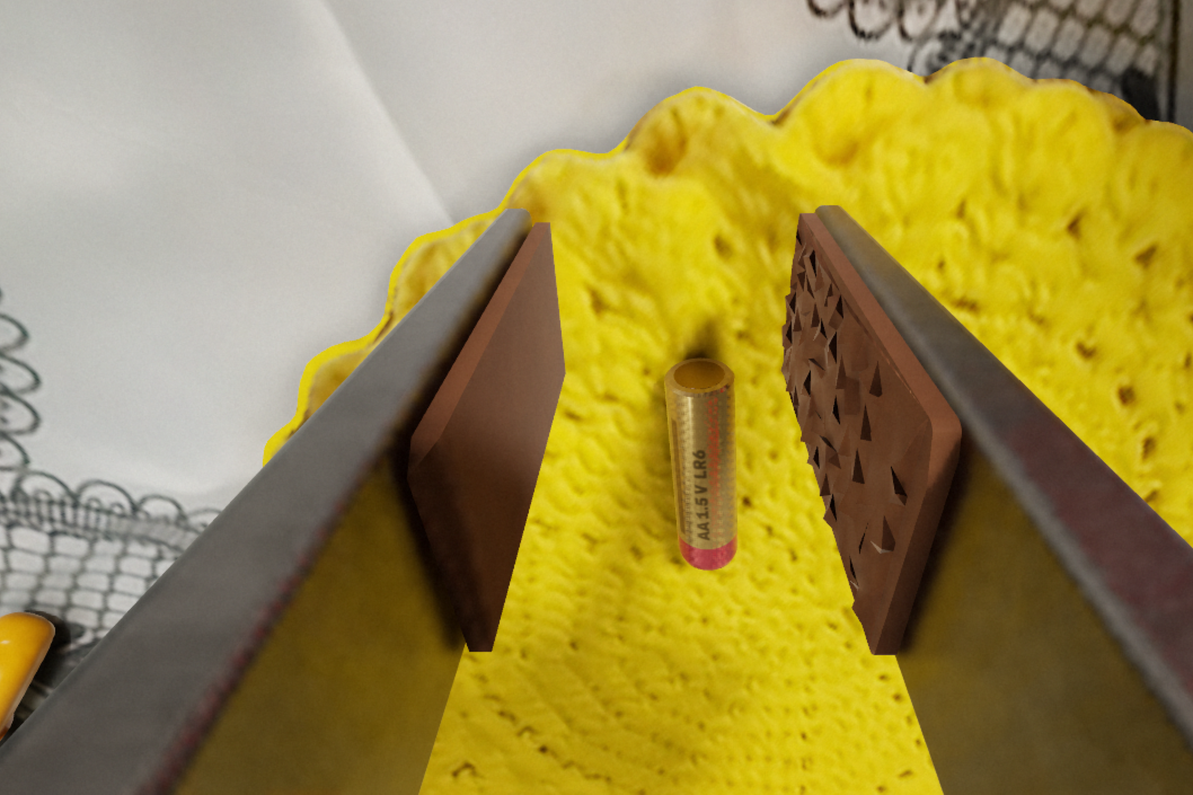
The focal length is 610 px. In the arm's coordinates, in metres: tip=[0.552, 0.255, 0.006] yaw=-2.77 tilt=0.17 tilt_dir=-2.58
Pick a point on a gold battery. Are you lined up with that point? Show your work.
Gold battery: at (710, 531)
Where the gripper would land: (648, 243)
Gap right in the image ≈ 0.011 m
Gap up in the image ≈ -0.061 m
Image right, in the arm's axes = (cos(yaw), sin(yaw)) = (cos(-2.77), sin(-2.77)) = (-0.932, -0.363)
Image up, in the arm's axes = (-sin(yaw), cos(yaw)) = (0.363, -0.932)
Move = gap right × image right + gap up × image up = 0.011 × (-0.932, -0.363) + (-0.061) × (0.363, -0.932) = (-0.032, 0.053) m
New position = tip + move = (0.552, 0.255) + (-0.032, 0.053) = (0.520, 0.308) m
Distance to move = √((-0.032)² + 0.053²) = 0.062 m
Lined up (within 0.02 m)? 0.062 ≥ 0.02, so no
